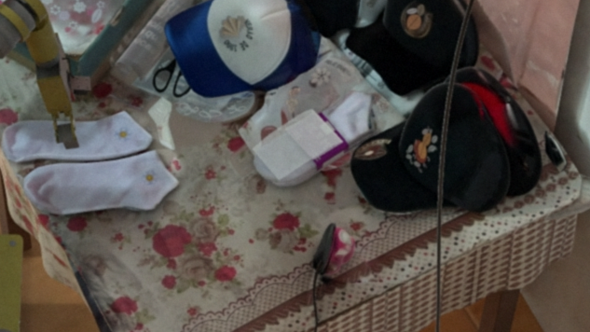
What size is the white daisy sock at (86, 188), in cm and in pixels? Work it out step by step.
Real size ≈ 25.5 cm
Opposite edges: (26, 197), (174, 177)
Size in the image = √((174 - 26)² + (197 - 177)²) = 149 px
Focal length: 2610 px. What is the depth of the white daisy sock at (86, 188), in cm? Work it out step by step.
Depth = focal length · real size / size in the image = 2610 · 25.5 / 149 = 446.7 cm
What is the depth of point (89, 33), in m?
4.570
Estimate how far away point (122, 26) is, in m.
4.537
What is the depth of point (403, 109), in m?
4.501
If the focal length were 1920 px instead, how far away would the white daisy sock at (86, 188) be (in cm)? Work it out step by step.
Depth = focal length · real size / size in the image = 1920 · 25.5 / 149 = 328.6 cm
